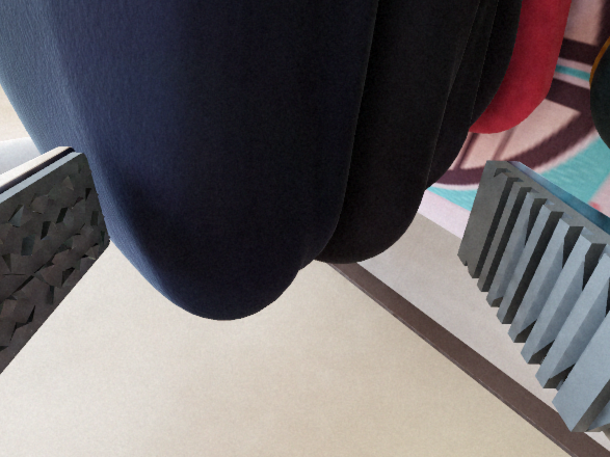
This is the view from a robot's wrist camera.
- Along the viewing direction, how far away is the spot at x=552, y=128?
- Around 17.3 cm.
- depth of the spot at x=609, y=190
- I'd estimate 16.9 cm.
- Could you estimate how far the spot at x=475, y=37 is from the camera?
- Approximately 9.5 cm.
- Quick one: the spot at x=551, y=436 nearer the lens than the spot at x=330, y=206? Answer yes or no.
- No.
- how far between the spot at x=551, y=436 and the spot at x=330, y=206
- About 99.6 cm.
